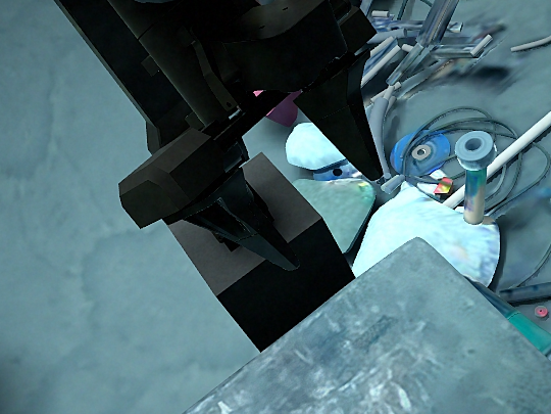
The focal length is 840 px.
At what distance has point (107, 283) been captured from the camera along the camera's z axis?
4.875 feet

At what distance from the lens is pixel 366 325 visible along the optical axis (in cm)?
77.6

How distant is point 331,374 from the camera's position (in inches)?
29.94

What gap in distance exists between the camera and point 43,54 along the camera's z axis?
6.769ft

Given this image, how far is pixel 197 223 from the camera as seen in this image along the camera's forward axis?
0.483 m

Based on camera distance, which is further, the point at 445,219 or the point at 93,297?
the point at 93,297

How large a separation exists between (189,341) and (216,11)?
941 mm

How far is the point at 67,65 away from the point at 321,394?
1438mm

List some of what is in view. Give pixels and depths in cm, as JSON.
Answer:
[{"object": "blue disc", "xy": [413, 163], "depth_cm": 139.6}]

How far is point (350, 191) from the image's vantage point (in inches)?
52.81

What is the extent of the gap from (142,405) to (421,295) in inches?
26.01

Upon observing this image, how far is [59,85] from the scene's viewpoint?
6.396 ft

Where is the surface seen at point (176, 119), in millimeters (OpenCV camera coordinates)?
(-93, -82, 784)

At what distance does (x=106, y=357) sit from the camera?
137.9 centimetres

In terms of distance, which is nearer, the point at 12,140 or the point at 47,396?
the point at 47,396

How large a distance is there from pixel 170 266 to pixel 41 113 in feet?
2.125

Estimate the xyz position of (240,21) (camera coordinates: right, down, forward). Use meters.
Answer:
(-0.019, -0.100, 0.454)

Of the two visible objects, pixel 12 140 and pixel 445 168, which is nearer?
pixel 445 168
